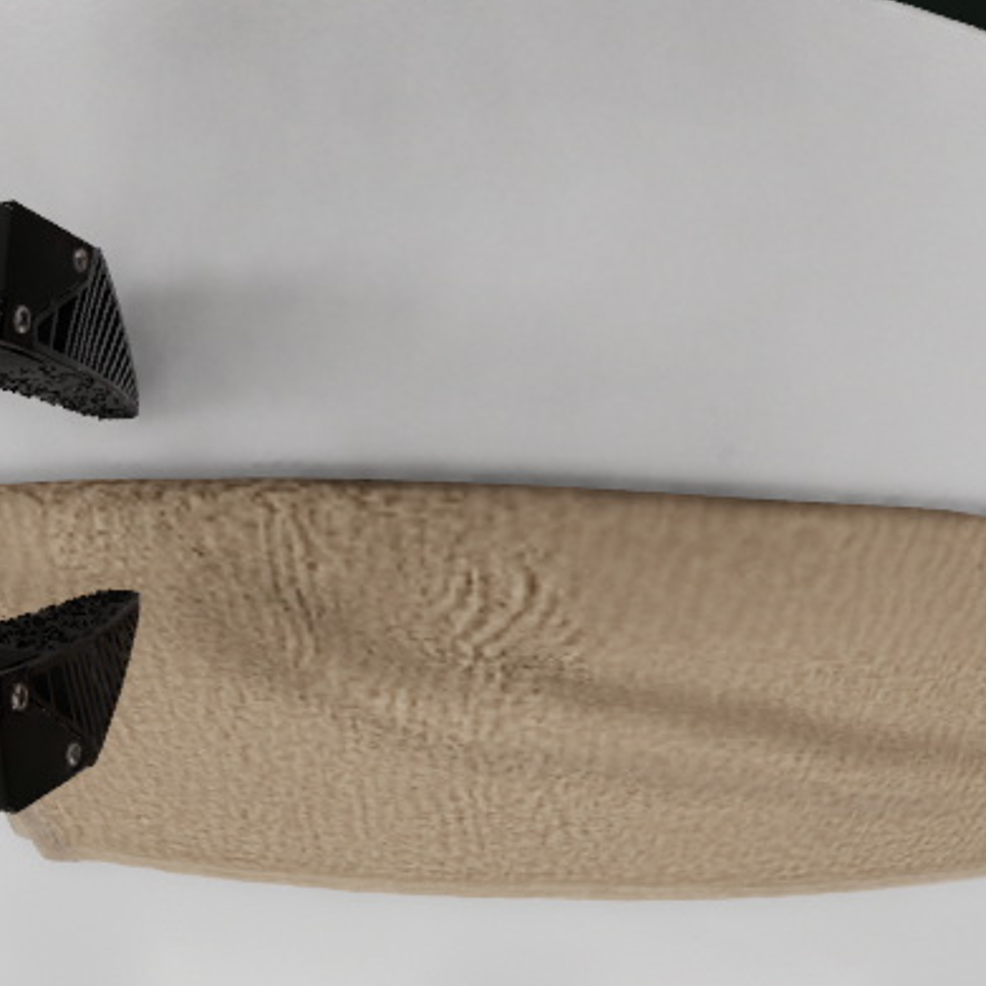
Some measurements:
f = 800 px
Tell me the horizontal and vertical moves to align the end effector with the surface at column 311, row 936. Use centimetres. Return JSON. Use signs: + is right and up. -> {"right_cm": 2.3, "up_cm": -17.9}
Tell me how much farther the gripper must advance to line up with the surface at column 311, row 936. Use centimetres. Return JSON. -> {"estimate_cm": 10.3}
